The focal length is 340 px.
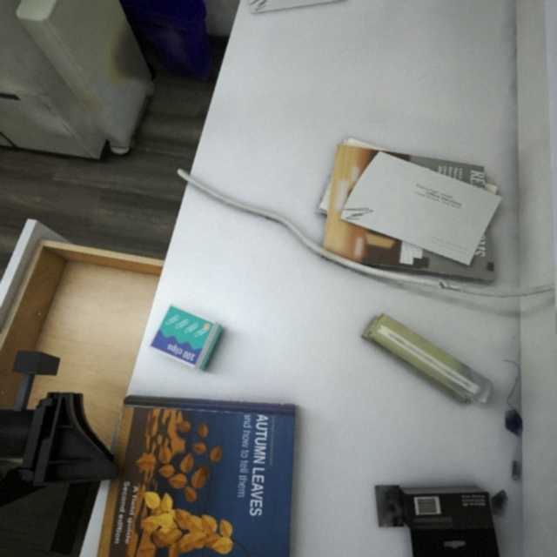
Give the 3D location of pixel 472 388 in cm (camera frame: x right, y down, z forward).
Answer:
(25.9, 14.7, 46.1)

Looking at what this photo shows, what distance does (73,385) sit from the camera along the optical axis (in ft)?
2.212

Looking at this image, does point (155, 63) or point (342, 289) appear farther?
point (155, 63)

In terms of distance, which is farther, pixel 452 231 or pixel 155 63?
pixel 155 63

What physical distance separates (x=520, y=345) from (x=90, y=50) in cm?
159.0

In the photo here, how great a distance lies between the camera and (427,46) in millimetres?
702

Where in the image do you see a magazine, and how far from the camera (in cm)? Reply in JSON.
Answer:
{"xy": [392, 254], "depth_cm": 55.1}

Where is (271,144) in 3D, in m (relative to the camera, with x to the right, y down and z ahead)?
(-0.012, -0.248, 0.640)

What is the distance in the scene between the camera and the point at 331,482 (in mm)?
482

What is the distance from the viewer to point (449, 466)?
1.597ft

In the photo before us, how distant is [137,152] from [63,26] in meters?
0.584

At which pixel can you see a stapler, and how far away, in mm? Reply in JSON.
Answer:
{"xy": [381, 335], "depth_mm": 488}

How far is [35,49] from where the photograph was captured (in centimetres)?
114.8

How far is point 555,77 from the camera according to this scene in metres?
0.079

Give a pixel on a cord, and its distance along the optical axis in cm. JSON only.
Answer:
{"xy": [551, 286], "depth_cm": 44.6}

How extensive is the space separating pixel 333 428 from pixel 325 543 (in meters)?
0.143

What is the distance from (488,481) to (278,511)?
0.973ft

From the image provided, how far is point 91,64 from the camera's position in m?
1.275

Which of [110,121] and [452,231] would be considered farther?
[110,121]

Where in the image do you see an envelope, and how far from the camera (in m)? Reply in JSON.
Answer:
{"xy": [386, 205], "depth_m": 0.572}

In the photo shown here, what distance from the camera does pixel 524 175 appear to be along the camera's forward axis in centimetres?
59.9
